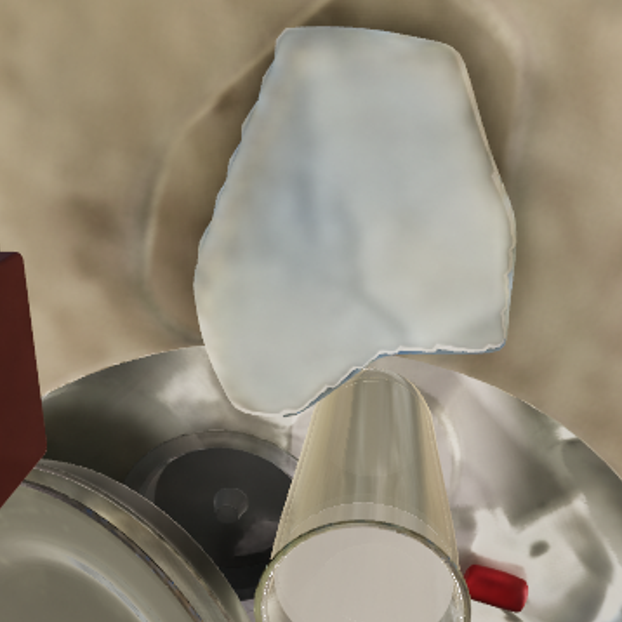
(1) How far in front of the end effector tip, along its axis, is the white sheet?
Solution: To be level with the white sheet, the gripper must still advance 4.3 cm.
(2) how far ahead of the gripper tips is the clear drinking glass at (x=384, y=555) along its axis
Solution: The approach-axis offset between the TCP and the clear drinking glass at (x=384, y=555) is 12.0 cm.
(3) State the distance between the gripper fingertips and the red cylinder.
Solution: The gap between the jaw tips and the red cylinder is about 32.5 cm.
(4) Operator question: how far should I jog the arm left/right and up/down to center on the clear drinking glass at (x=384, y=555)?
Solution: The alignment correction needed for the clear drinking glass at (x=384, y=555) in the tool frame is 0.4 cm to the right and 12.6 cm down.
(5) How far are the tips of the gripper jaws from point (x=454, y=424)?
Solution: The separation between the fingertips and point (x=454, y=424) measures 27.2 cm.
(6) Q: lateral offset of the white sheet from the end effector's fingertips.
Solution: Measured left/right from the fingertips, the white sheet sits 0.2 cm to the right.
